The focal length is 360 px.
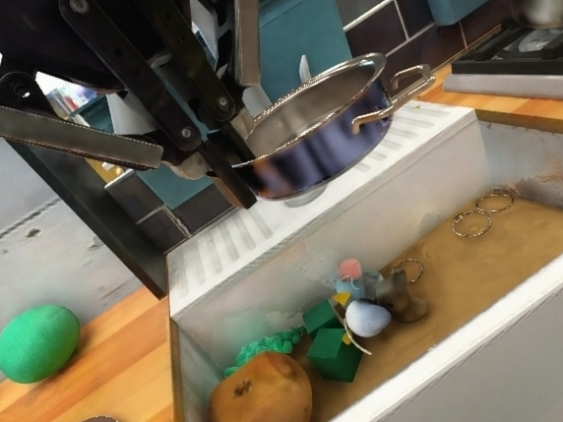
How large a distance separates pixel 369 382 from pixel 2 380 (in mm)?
368

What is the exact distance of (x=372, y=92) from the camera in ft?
0.514

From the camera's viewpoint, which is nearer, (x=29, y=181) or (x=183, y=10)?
(x=183, y=10)

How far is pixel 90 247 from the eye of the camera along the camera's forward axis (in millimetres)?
345

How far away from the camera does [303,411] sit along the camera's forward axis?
23.3 centimetres

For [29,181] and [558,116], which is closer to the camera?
[558,116]

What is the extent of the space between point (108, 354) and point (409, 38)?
442 mm

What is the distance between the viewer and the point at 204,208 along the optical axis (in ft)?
1.306

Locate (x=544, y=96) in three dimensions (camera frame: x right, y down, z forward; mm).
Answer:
(203, -88, 280)

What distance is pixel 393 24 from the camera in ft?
1.283

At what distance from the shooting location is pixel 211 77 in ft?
0.496

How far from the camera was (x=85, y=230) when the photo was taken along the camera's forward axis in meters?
0.338

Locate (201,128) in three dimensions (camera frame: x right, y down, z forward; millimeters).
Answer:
(-75, -77, 331)

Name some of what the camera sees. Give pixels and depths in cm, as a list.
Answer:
- green ball (46, 342): 30.2 cm
- green block (328, 348): 28.6 cm
- small metal pan (324, 135): 14.9 cm

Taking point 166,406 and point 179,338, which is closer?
point 166,406

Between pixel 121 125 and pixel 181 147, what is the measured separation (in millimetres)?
155

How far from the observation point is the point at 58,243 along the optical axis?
0.335m

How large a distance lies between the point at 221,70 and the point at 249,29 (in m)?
0.023
